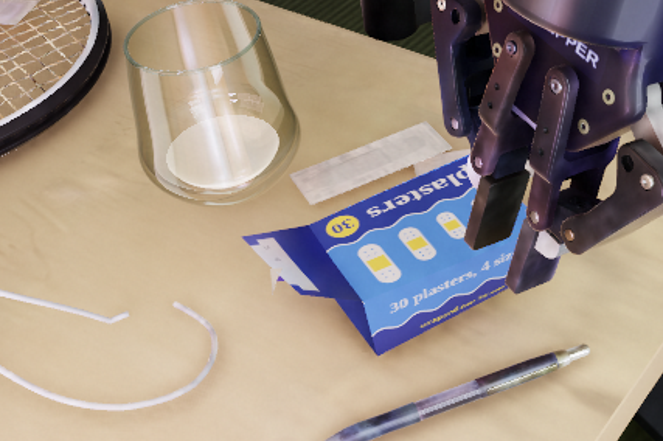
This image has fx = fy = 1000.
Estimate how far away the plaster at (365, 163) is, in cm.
62.9
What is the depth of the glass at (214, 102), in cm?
54.5
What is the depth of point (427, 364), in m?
0.498
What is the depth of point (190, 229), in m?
0.586
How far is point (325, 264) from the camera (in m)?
0.490
